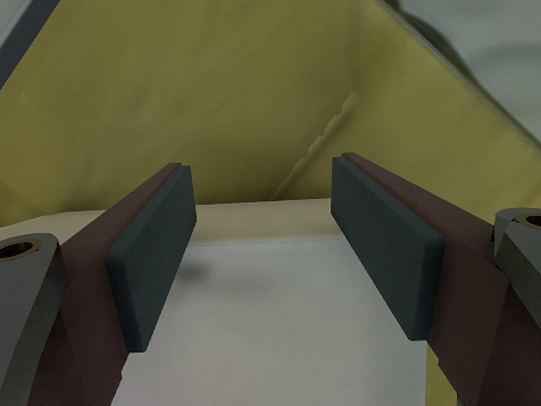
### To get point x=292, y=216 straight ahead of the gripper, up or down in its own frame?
down

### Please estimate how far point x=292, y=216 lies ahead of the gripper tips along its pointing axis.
1.8 centimeters

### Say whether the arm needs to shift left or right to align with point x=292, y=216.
right

